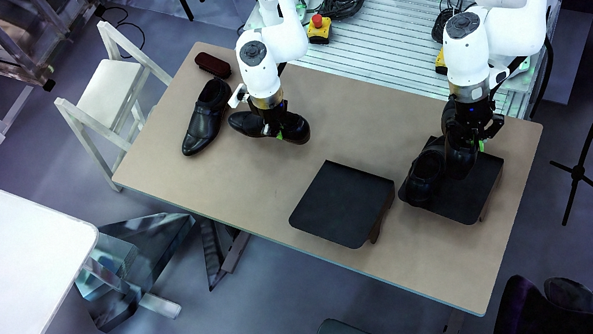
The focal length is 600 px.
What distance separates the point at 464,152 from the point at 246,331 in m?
1.469

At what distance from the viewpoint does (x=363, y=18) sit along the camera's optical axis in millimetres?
2224

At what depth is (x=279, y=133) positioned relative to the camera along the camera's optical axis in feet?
5.643

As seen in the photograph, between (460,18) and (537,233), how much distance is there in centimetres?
153.6

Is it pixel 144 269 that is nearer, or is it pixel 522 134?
pixel 522 134

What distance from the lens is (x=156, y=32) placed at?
11.368ft

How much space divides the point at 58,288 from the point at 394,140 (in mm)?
1105

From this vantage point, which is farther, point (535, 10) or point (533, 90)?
point (533, 90)

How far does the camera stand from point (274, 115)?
1.618 metres

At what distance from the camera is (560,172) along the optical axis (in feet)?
8.451

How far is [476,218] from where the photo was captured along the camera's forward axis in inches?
59.35

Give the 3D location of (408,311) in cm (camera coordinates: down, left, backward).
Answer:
(58.1, -45.3, -241.9)

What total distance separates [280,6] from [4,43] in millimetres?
2071

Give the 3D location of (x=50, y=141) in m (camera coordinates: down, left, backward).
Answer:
(-0.139, 1.323, -3.225)

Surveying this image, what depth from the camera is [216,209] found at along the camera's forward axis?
5.910 ft

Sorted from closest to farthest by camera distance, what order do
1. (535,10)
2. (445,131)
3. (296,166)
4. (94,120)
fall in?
1. (535,10)
2. (445,131)
3. (296,166)
4. (94,120)

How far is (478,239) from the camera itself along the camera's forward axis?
1.600 meters
